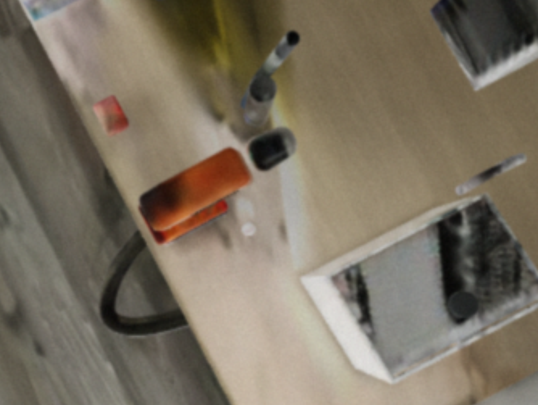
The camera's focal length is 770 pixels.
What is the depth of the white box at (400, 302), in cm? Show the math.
Real size ≈ 27.1 cm
Opposite edges: (335, 337), (518, 240)
Size in the image = √((518 − 335)² + (337 − 240)²) = 207 px
Distance = focal length × real size ÷ size in the image = 770 × 27.1 ÷ 207 = 100.8 cm
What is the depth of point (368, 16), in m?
1.16
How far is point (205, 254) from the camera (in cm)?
113.3
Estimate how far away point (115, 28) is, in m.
1.16
